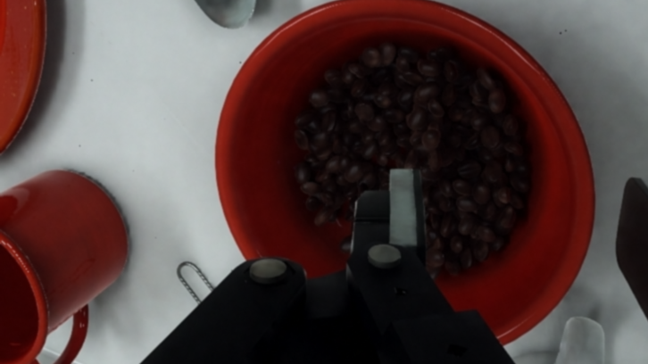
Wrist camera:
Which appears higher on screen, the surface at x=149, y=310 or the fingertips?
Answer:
The fingertips.
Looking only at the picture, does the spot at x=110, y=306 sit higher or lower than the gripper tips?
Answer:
Lower.
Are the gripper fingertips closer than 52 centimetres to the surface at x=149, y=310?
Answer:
Yes.
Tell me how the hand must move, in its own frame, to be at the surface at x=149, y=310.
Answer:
17.1 centimetres left / 18.4 centimetres down / 22.1 centimetres forward.
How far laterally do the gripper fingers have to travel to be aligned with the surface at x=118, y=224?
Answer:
18.3 centimetres left.
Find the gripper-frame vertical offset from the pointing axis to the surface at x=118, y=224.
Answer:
12.3 centimetres down.
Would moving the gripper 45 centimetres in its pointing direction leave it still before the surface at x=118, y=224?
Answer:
No.
